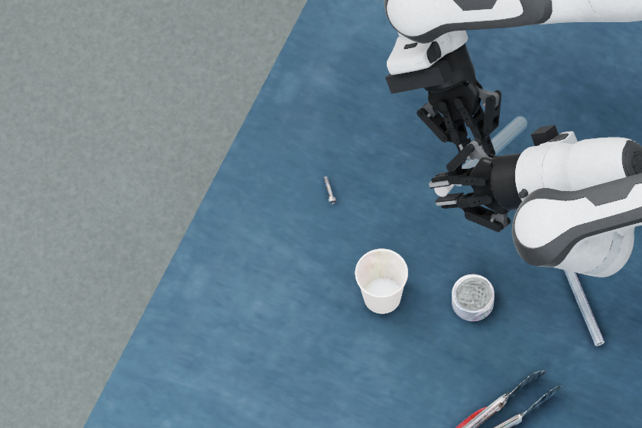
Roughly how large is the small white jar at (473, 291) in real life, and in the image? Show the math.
True size ≈ 6.3 cm
Edges: (473, 274), (473, 317)
Size in the image = 317 - 274 = 43 px
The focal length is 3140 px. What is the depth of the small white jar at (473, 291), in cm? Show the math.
Distance = focal length * true size / size in the image = 3140 * 6.3 / 43 = 460.0 cm
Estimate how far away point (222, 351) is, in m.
4.50
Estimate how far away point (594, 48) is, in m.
4.66
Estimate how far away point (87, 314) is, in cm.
532.7
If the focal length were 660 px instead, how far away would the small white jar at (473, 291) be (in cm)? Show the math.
Distance = focal length * true size / size in the image = 660 * 6.3 / 43 = 96.7 cm
